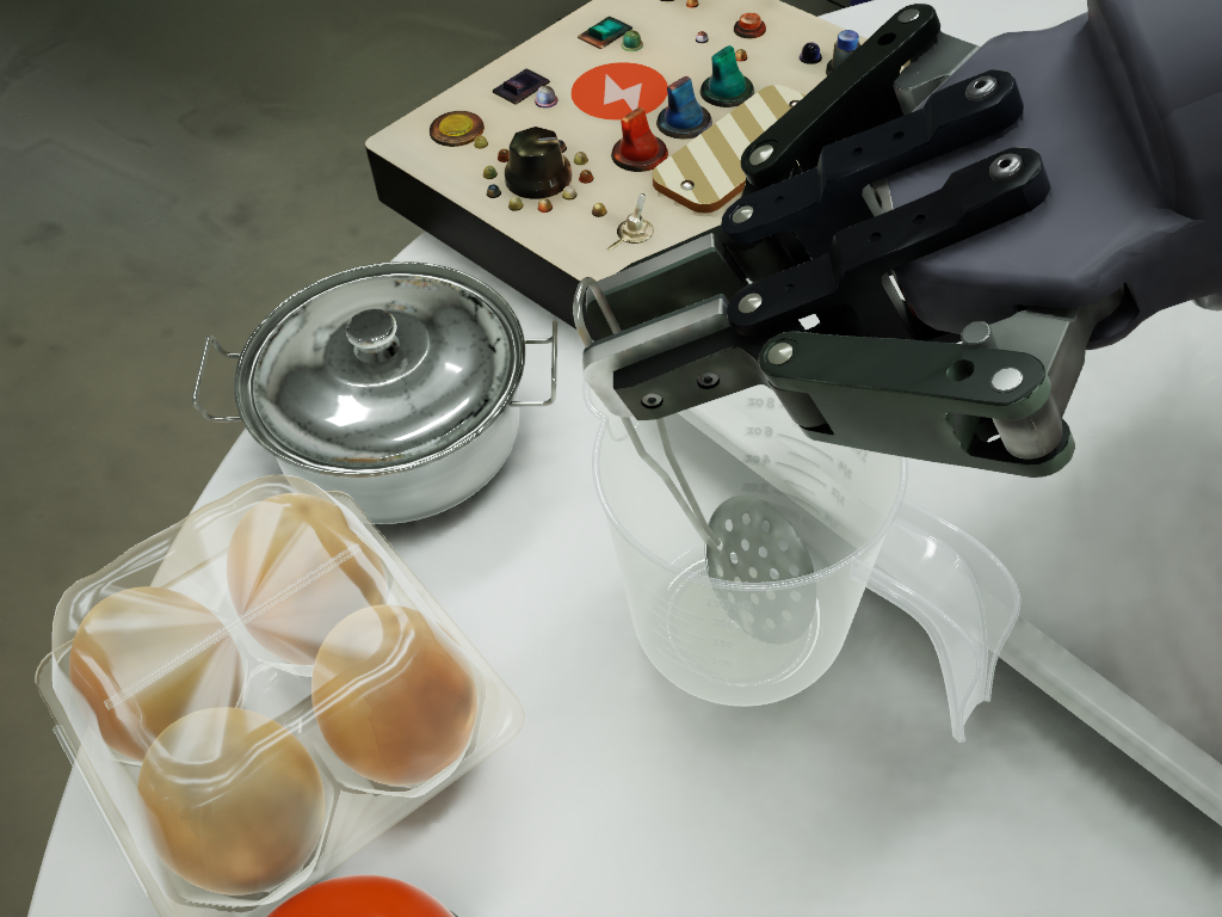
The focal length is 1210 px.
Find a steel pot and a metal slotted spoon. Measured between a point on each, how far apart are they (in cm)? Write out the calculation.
Steel pot: pixel (412, 493), depth ≈ 40.0 cm
Metal slotted spoon: pixel (801, 555), depth ≈ 38.1 cm
Offset in the image plane ≈ 12.7 cm
Depth offset = 40.0 − 38.1 = 1.9 cm
Total distance = √(offset in the image plane² + depth offset²) = √(12.7² + 1.9²) = 12.8 cm
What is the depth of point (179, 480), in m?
1.384
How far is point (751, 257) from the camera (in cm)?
28.2
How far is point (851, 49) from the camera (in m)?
0.506
